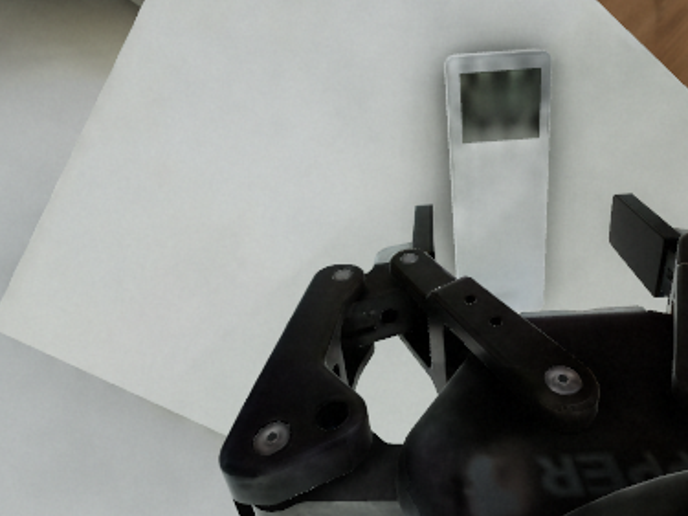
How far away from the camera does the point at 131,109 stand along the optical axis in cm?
19.8

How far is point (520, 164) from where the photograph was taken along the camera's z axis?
15.8 cm

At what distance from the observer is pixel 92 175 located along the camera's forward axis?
21.9cm

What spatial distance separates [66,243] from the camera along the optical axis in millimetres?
242

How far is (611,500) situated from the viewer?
40mm

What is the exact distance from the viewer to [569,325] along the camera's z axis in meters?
0.087

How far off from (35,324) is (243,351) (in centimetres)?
10.8

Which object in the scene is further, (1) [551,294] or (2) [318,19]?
(1) [551,294]

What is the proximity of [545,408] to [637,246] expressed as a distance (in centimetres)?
9.3

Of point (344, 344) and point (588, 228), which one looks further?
point (588, 228)

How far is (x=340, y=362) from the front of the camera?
0.342 feet

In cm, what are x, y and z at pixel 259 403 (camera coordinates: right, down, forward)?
(-1.3, 2.5, 8.6)

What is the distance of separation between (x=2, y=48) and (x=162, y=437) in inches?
16.04

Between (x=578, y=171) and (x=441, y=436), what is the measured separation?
0.152 metres

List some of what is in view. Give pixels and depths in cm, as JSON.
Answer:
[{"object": "white box", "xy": [499, 103], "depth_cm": 14.7}]

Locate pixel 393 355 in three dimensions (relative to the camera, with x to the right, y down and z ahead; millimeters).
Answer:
(33, 52, 247)

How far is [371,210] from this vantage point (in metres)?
0.202

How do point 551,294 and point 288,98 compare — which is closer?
point 288,98
